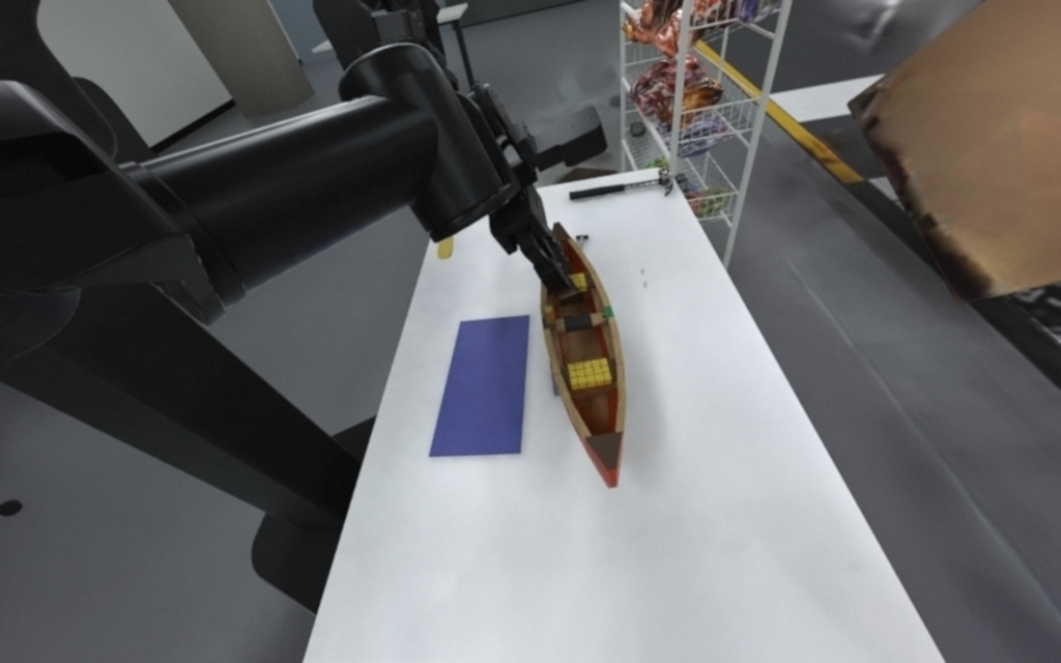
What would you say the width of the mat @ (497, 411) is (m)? Roughly 0.131 meters.
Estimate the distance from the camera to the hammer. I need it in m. Roughly 0.910 meters.
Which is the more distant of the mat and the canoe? The mat.
